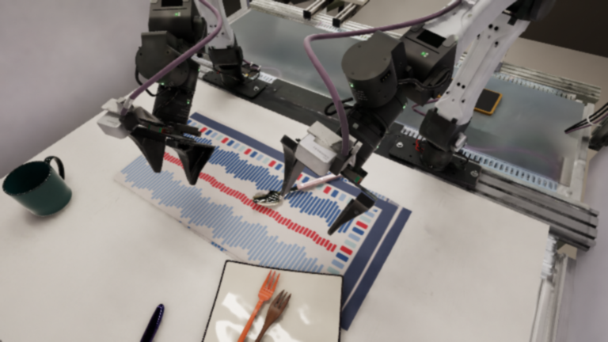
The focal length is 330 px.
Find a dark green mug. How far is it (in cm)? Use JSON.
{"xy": [42, 201], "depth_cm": 67.2}
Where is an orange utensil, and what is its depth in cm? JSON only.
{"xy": [264, 294], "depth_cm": 57.2}
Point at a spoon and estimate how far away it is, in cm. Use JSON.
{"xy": [267, 199], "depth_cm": 70.9}
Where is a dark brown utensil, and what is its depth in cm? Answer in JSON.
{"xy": [271, 317], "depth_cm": 54.3}
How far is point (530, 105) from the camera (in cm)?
88.9
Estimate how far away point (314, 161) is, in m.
0.35
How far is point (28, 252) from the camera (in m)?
0.66
